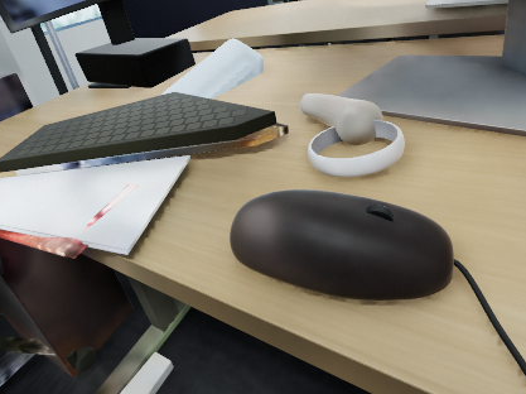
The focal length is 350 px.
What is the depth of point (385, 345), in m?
0.180
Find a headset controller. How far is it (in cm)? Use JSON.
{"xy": [348, 120], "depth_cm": 34.9}
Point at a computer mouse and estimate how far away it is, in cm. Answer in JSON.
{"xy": [302, 241], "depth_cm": 20.4}
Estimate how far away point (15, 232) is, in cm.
33.6
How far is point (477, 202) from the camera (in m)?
0.254
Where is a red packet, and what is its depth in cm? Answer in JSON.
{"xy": [56, 243], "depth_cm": 30.1}
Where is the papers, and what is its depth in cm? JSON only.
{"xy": [77, 198], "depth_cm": 35.7}
